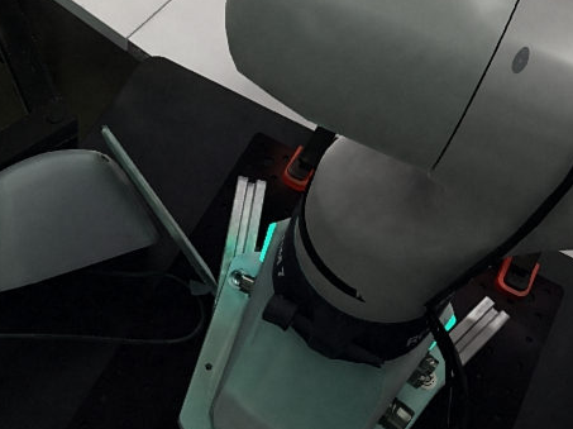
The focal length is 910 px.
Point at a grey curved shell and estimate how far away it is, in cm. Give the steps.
Location: (32, 209)
Endpoints: (25, 159), (66, 278)
Size in pixels = √((66 − 25)² + (278 − 159)²) = 126 px
Actual size ≈ 10.2 cm
Depth = focal length × actual size ÷ size in pixels = 910 × 10.2 ÷ 126 = 73.7 cm
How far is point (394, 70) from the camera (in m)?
0.402
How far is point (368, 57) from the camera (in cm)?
40.4
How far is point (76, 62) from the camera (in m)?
2.020
